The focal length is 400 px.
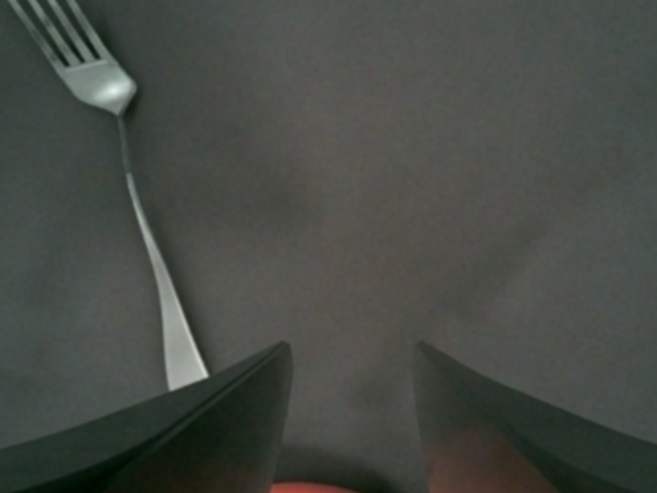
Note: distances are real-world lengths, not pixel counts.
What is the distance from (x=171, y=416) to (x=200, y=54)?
0.500ft

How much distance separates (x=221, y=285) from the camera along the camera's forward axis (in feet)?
0.589

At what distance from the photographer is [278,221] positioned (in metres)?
0.174

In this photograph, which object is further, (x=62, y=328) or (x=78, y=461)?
(x=62, y=328)

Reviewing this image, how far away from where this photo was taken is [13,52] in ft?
0.550

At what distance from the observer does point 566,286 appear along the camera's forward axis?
0.175 m

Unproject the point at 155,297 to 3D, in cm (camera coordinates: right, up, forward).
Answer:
(-7.4, -2.3, 18.1)

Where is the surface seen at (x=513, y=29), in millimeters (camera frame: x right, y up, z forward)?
(75, 87, 159)

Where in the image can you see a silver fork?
(109, 84)

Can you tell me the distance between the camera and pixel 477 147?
0.167m

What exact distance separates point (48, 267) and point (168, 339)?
2.32 inches

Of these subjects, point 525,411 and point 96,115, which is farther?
point 96,115

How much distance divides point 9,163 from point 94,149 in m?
0.034

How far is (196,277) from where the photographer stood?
0.179 m

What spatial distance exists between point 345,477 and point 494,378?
0.287 ft

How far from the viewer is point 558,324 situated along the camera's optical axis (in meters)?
0.177

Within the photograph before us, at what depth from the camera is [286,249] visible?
0.577 ft

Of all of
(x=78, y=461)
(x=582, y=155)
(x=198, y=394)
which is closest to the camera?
(x=78, y=461)
